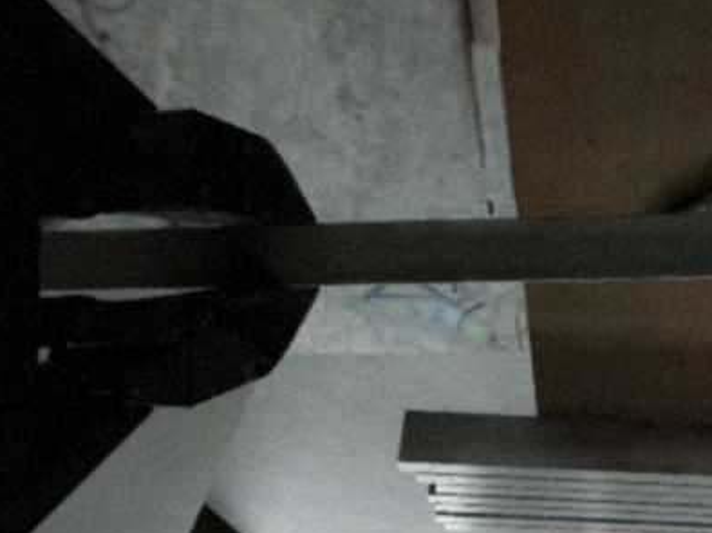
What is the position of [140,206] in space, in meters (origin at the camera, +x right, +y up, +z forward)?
(-0.041, 0.013, 0.123)

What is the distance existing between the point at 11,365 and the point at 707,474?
0.477 meters

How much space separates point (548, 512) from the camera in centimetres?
48.8

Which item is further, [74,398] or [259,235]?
[259,235]

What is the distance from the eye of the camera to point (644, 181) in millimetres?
250

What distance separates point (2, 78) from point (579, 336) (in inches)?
13.97

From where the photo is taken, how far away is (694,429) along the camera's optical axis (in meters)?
0.412

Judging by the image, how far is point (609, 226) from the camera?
146 millimetres

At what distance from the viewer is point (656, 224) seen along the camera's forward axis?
142 mm

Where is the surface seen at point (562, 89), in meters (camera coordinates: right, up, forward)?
(0.097, 0.083, 0.225)

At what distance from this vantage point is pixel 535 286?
32.8cm

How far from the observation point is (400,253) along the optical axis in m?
0.168

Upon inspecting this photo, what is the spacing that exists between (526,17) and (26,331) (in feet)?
0.665

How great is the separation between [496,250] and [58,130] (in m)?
0.109

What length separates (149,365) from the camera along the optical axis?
12.6cm

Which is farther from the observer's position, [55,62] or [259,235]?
[259,235]

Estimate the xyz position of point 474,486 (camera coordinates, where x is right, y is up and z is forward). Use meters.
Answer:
(0.110, -0.192, 0.467)

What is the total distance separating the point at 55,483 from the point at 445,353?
2070 millimetres

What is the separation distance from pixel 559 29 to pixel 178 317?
18.3 centimetres

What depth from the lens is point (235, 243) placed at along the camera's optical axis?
18.6 centimetres
